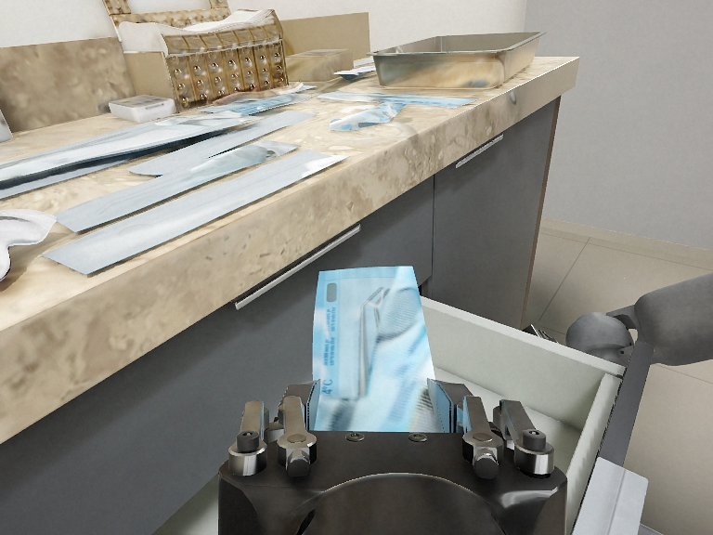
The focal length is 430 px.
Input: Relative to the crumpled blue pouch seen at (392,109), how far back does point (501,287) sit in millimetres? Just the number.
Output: 382
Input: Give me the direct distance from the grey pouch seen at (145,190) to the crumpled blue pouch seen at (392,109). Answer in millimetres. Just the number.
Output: 310
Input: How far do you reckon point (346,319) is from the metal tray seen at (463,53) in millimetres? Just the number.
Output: 473
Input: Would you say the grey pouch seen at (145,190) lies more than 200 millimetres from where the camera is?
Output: yep
